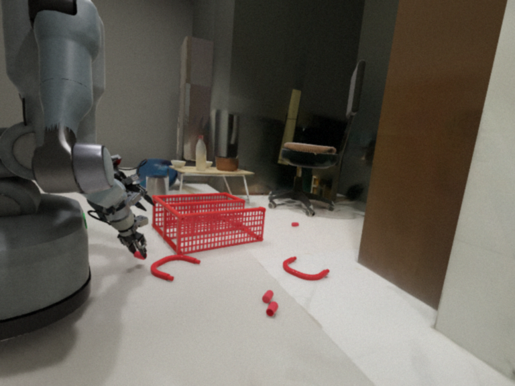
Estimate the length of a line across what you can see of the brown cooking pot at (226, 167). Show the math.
Physical size ≈ 17.4 cm
Opposite edges: (216, 164), (238, 163)
Apparent size = √((238 - 216)² + (164 - 163)²) = 22 px
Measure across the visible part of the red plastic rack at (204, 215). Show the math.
Physical size ≈ 60.2 cm
Opposite edges: (151, 225), (264, 221)
Apparent size = √((264 - 151)² + (225 - 221)²) = 113 px
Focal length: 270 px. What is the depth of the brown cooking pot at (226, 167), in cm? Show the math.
Depth = focal length × physical size / apparent size = 270 × 17.4 / 22 = 213.5 cm
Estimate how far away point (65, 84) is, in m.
0.50
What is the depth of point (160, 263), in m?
1.02
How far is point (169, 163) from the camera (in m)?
2.48
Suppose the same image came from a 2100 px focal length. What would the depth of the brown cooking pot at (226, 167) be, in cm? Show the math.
Depth = focal length × physical size / apparent size = 2100 × 17.4 / 22 = 1660.9 cm
